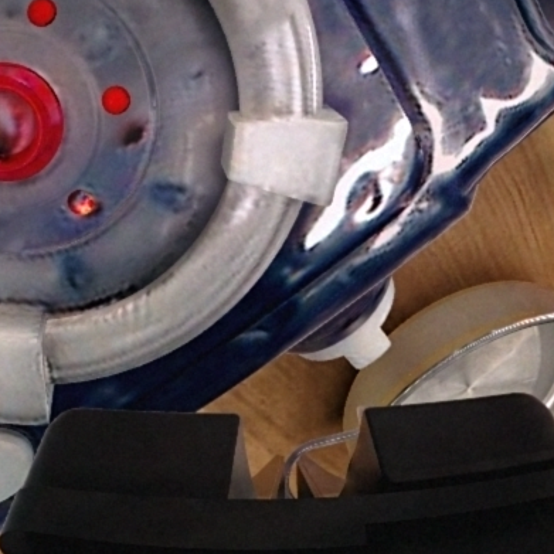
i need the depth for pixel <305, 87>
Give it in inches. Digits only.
2.5

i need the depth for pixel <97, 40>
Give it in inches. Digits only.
2.3

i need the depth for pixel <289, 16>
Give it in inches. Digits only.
2.3

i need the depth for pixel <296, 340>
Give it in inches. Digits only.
3.9

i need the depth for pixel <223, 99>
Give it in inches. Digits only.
2.6

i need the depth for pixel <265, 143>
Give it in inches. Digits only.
2.5

